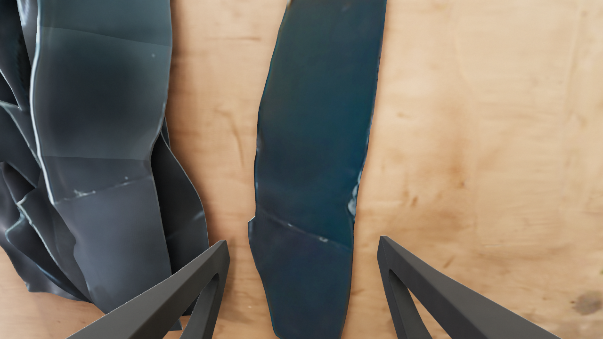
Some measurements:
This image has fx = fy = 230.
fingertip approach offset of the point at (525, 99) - 2.6cm
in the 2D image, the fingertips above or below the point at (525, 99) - below
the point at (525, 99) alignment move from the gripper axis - 10.4cm to the right, 6.7cm up
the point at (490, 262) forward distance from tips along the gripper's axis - 0.9cm
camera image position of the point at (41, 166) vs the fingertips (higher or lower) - higher
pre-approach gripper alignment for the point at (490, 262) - 10.6cm to the right, 1.9cm down
